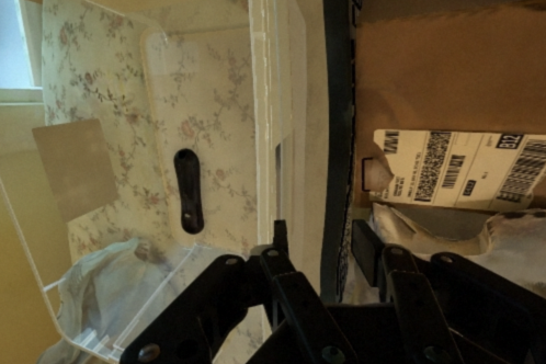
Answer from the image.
Measured at the fingertips, my distance to the long black slab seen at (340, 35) is 0.168 m.
Measured at the fingertips, my distance to pixel (394, 181) is 0.190 m.
The horizontal and vertical correction to target pixel (391, 166) is 0.105 m to the right and 0.012 m up.
The gripper's remaining advance to be level with pixel (391, 166) is 0.144 m.
